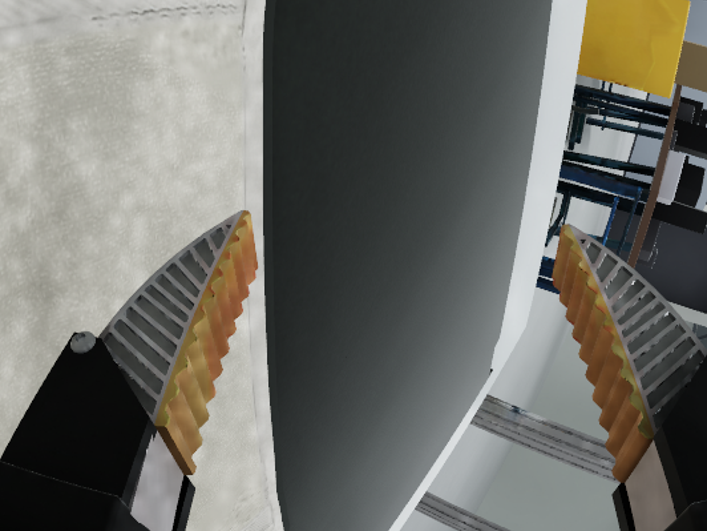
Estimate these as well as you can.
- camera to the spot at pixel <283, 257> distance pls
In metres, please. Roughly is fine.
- I'd estimate 0.23 m.
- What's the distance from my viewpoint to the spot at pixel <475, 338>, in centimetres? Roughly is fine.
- Somewhere near 60 cm.
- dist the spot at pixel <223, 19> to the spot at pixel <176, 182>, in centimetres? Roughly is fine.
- Straight line: 5 cm.
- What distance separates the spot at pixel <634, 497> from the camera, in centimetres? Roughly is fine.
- Looks like 7 cm.
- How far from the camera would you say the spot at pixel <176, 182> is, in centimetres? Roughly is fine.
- It's roughly 16 cm from the lens.
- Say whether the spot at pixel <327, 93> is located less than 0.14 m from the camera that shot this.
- no
